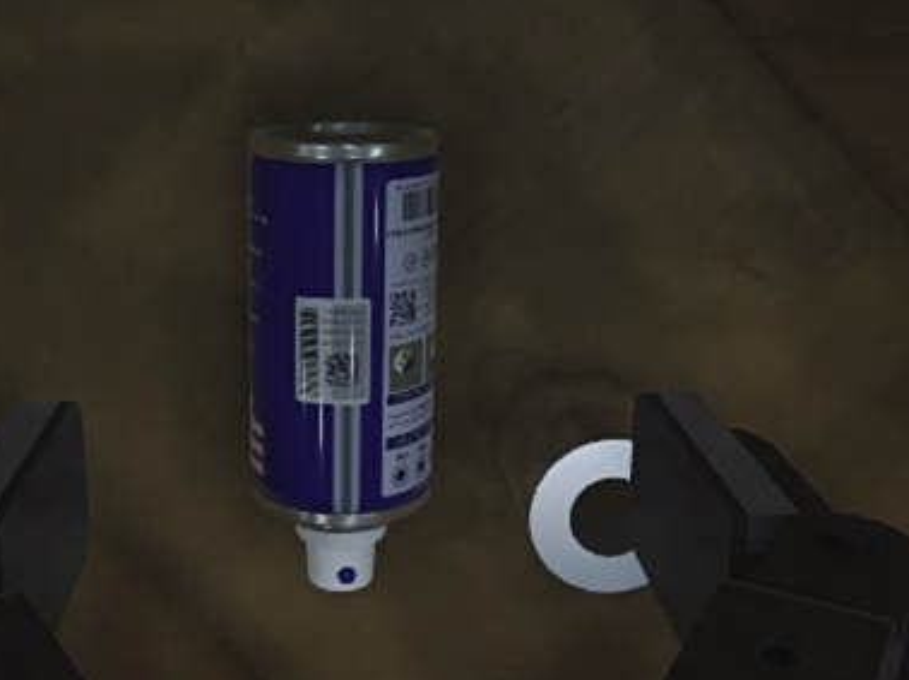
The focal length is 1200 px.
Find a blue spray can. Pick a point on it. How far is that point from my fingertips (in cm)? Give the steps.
Where the fingertips would meet: pixel (358, 465), depth ~ 15.4 cm
Blue spray can: pixel (349, 464), depth ~ 27.5 cm
Forward = object depth - fingertip depth = 27.5 - 15.4 = 12.1 cm
Right of the fingertips ~ 0.1 cm
Down from the fingertips ~ 2.1 cm
Straight-line distance = sqrt(forward**2 + right**2 + down**2) = sqrt(12.1**2 + 0.1**2 + 2.1**2) = 12.3 cm
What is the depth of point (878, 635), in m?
0.08
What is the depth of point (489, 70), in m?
0.30
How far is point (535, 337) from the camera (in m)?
0.32
